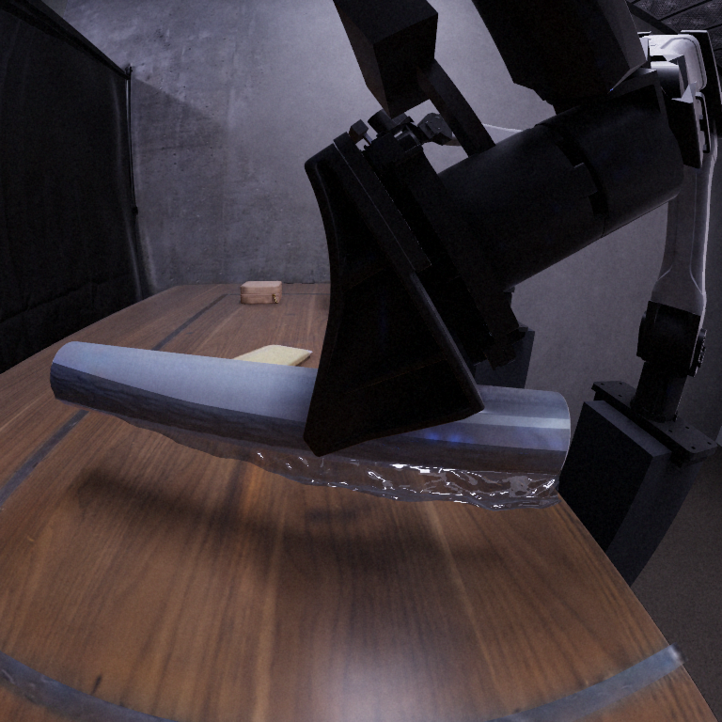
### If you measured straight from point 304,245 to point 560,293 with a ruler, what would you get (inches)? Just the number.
40.4

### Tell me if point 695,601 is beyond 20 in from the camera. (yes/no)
yes

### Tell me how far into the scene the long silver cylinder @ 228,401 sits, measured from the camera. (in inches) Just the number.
6.7

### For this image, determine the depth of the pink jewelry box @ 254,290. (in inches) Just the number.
34.9

